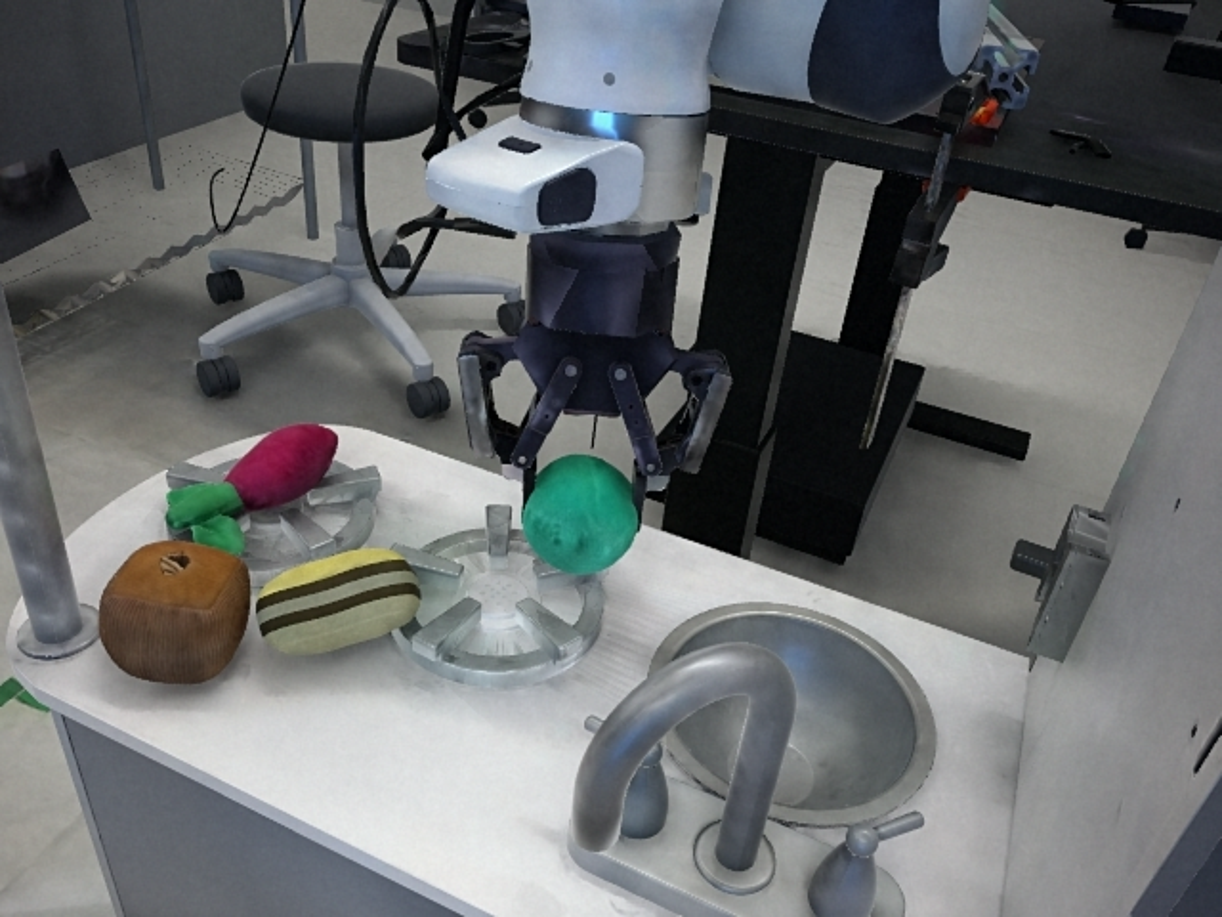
Query: Any idea how wide the green round toy located at (587, 518) is? Answer in a sentence.
Result: My estimate is 0.061 meters.
Query: I need to know which of the stool located at (329, 113) and the green round toy located at (587, 518) is farther from the camera. Answer in a sentence.
Result: It's the stool.
Query: Which lies at the greater depth: the brown rounded block located at (203, 604) or the tap spout? Answer in a sentence.
Result: I think the brown rounded block.
